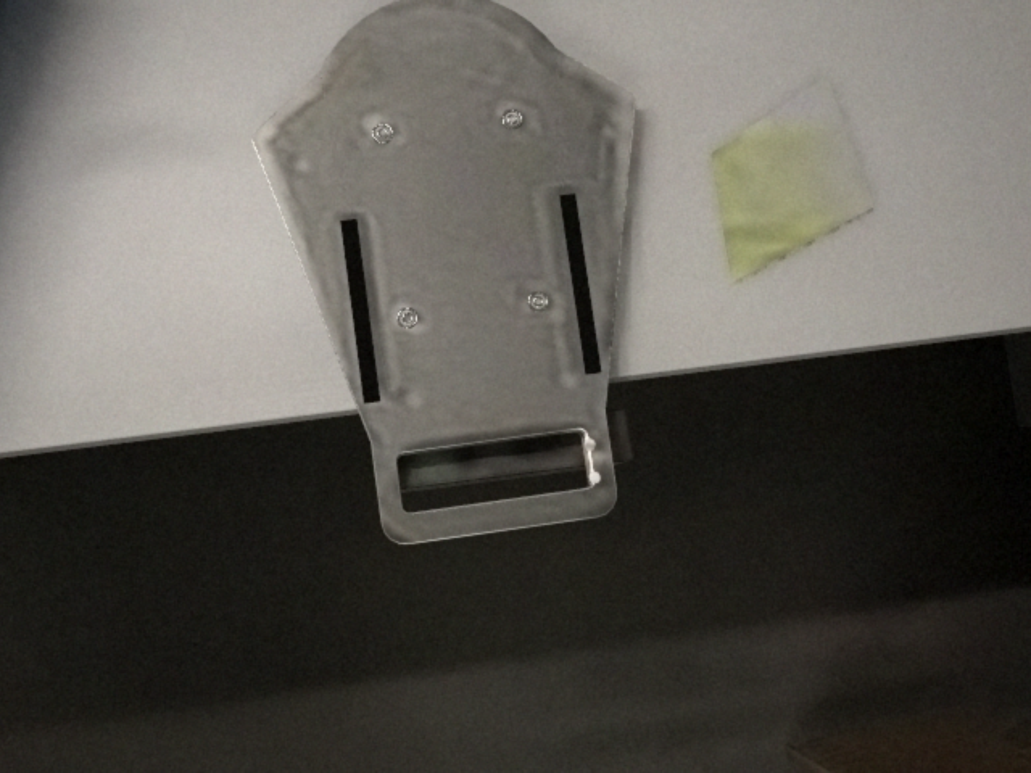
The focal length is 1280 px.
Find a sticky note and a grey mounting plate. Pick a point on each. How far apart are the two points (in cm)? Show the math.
Sticky note: at (811, 177), depth ~ 69.3 cm
Grey mounting plate: at (379, 187), depth ~ 65.2 cm
Difference across the image ~ 23.0 cm
Depth difference = 69.3 - 65.2 = 4.1 cm
Straight-line distance = sqrt(difference across the image**2 + depth difference**2) = sqrt(23.0**2 + 4.1**2) = 23.4 cm
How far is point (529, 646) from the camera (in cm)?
130.2
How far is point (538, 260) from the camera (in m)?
0.656
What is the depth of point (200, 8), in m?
0.675
